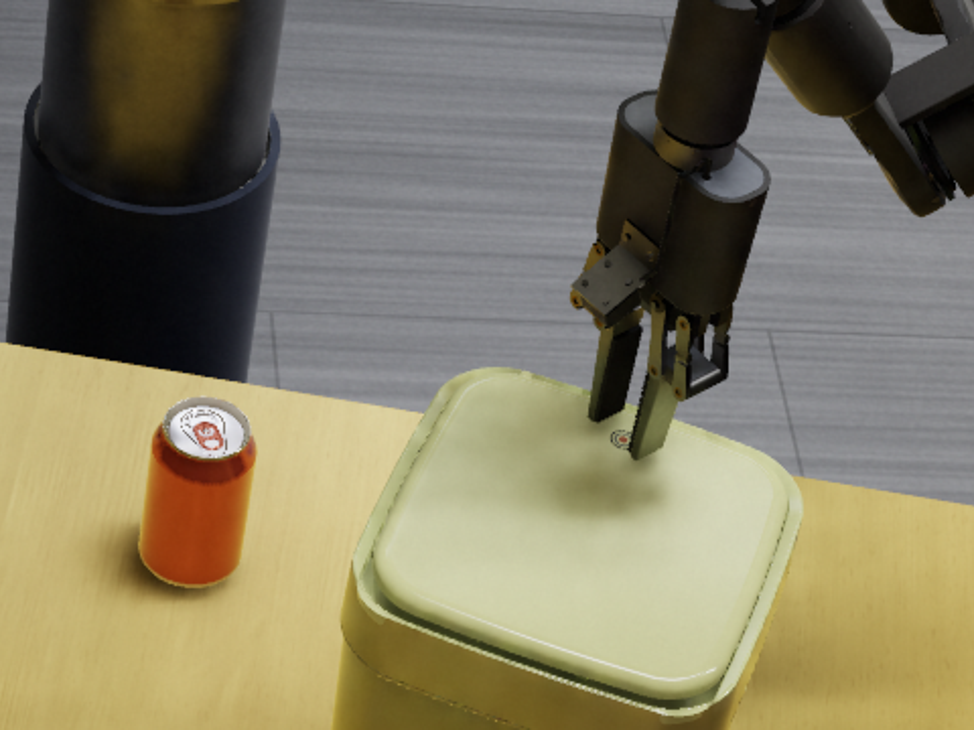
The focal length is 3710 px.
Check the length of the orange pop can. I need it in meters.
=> 0.12 m
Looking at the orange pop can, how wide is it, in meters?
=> 0.06 m
